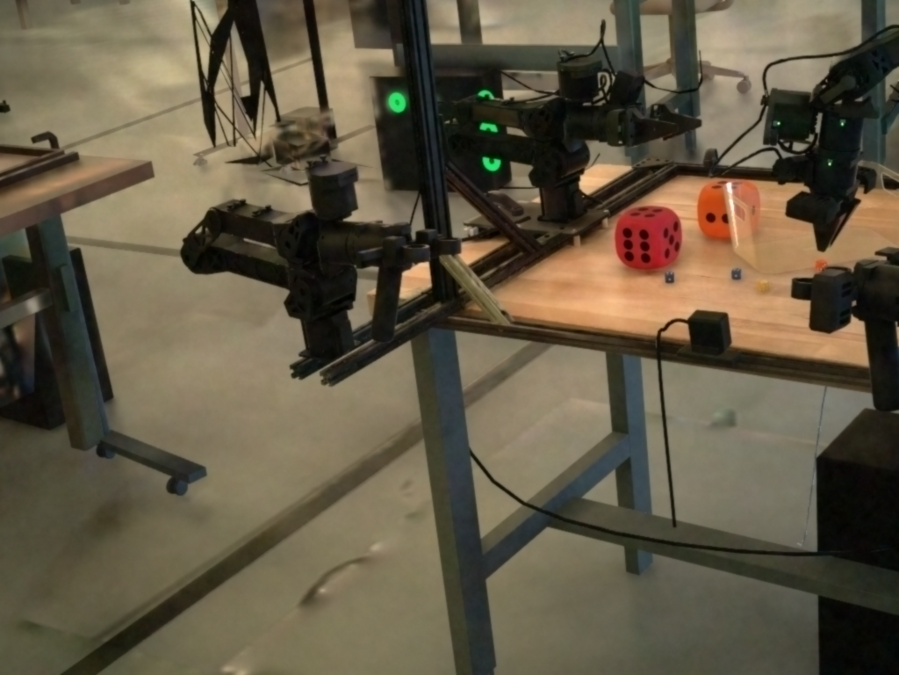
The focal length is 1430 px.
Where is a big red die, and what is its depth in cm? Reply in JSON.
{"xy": [661, 231], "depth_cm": 218.3}
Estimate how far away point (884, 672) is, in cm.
248.2
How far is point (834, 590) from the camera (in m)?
2.334
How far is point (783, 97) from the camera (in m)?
1.934
